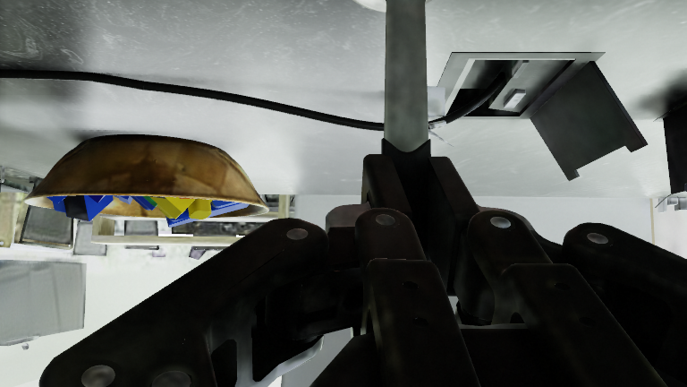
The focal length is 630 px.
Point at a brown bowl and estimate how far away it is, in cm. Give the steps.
Pixel: (218, 175)
Opposite edges: (52, 168), (250, 179)
Apparent span = √((250 - 52)² + (179 - 168)²) = 198 px
True span ≈ 26.5 cm
Depth = focal length · true span / apparent span = 630 · 26.5 / 198 = 84.3 cm
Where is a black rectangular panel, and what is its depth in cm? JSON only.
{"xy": [597, 117], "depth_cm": 58.6}
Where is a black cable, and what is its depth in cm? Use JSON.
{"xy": [272, 106], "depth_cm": 61.4}
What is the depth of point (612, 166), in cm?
105.2
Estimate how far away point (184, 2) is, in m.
0.442
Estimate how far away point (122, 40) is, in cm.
51.6
